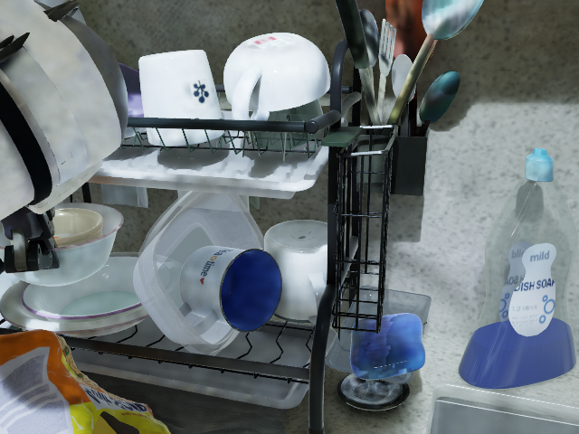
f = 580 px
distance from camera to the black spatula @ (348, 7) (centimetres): 53.3
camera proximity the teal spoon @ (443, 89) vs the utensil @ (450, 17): utensil
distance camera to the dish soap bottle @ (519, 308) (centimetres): 65.5
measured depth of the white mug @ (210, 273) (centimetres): 65.1
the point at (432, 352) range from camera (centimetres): 76.4
